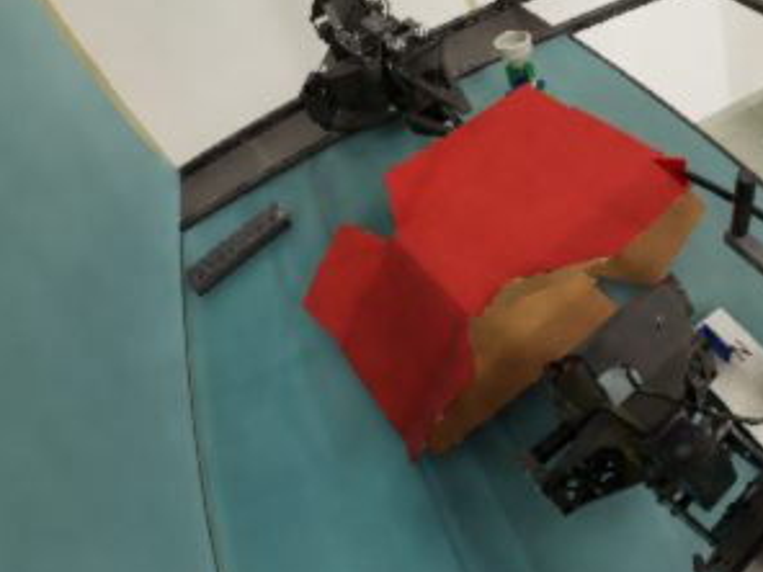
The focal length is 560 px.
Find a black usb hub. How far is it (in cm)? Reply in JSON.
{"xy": [274, 228], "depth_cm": 71.4}
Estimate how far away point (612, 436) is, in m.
0.317
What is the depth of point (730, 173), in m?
0.561
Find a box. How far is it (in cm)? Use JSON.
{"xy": [560, 217], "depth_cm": 48.1}
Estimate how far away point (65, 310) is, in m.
0.473
